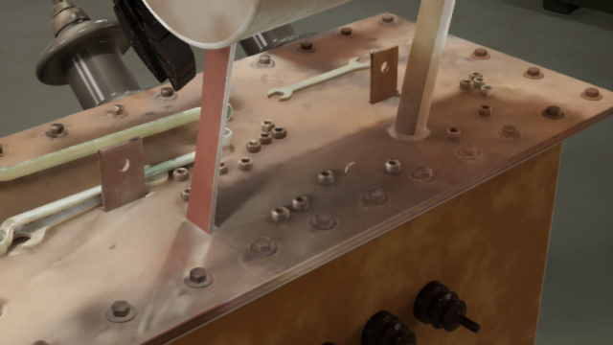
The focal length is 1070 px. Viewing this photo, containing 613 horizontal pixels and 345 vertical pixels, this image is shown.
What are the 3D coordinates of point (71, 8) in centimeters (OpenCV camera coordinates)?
(-28.7, -20.0, 130.5)

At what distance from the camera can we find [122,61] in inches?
50.91

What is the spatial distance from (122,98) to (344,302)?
375 millimetres

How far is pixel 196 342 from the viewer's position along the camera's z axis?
3.028ft

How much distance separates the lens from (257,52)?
1.42 metres

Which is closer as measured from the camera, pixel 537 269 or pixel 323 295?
pixel 323 295

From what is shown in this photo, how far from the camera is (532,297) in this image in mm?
1326

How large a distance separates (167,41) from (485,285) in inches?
18.54

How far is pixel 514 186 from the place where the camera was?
1.20 meters

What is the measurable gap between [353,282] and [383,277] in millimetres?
46

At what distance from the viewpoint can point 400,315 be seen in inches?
44.60

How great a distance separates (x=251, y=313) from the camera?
960mm

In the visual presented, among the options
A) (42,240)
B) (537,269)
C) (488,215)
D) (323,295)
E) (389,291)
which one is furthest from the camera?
(537,269)

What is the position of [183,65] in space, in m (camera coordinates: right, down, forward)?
(-0.121, -0.105, 1.055)

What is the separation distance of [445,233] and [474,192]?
0.06m

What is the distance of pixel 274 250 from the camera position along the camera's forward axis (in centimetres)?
92.4
